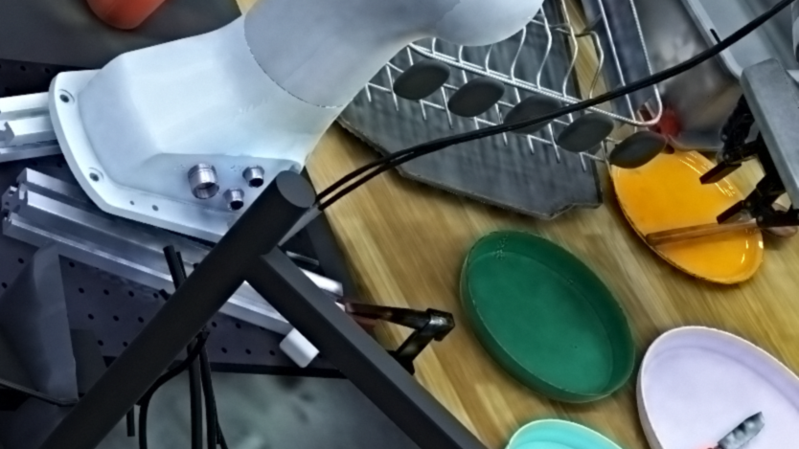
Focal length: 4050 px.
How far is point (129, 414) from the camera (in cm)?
310.2
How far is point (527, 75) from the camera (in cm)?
385.3
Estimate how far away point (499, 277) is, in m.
3.655
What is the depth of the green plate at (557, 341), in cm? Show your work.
Physical size ≈ 18.1 cm
Edges: (473, 246), (616, 389)
Apparent size = √((616 − 473)² + (389 − 246)²) = 202 px
Distance from the camera = focal length × physical size ÷ apparent size = 4050 × 18.1 ÷ 202 = 362.9 cm
